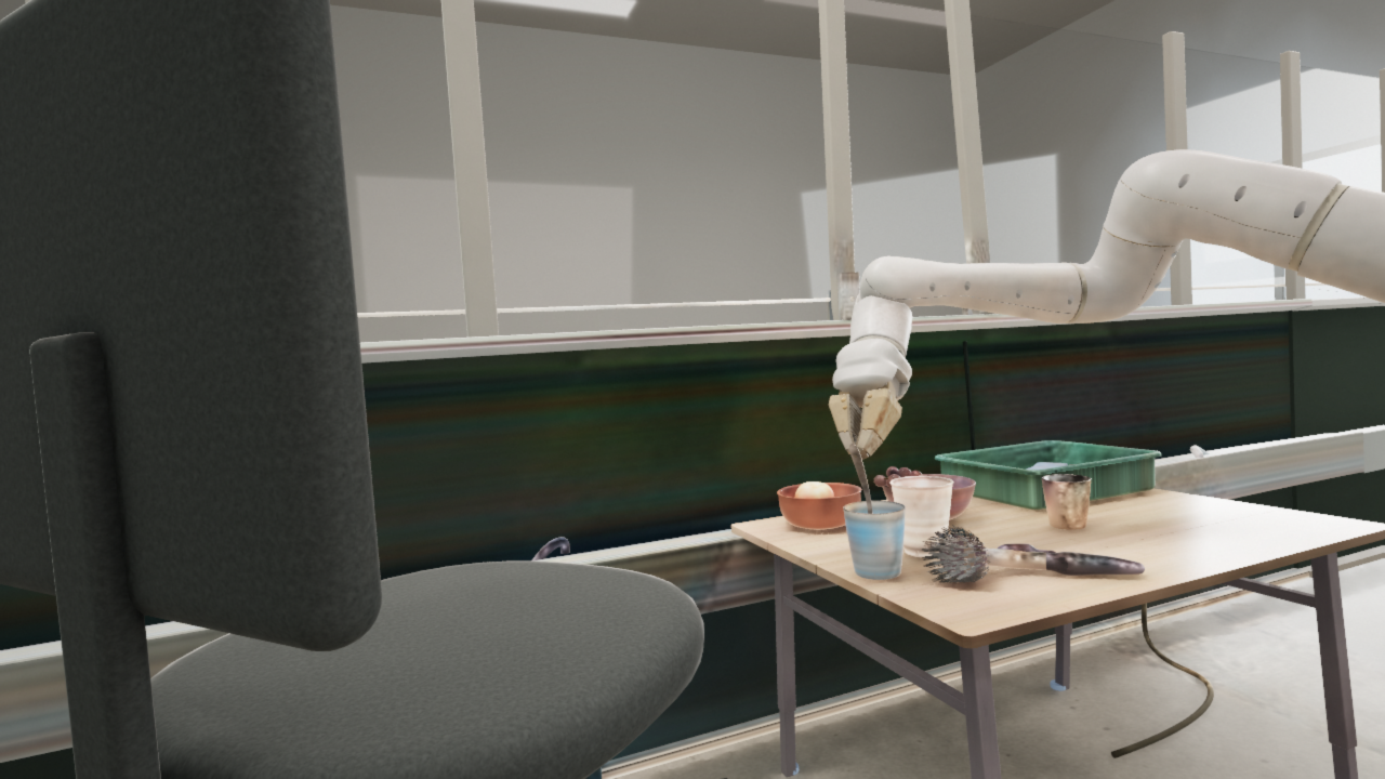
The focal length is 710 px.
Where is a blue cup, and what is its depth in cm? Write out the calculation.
Pixel: (880, 549)
Edge pixels: (848, 540), (903, 540)
Apparent size = 903 - 848 = 55 px
Actual size ≈ 7.1 cm
Depth = focal length * actual size / apparent size = 710 * 7.1 / 55 = 91.7 cm
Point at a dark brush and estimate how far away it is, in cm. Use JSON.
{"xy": [958, 557], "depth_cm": 91.7}
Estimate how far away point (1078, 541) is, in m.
1.053
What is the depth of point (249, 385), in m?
0.357
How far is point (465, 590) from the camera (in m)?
0.791
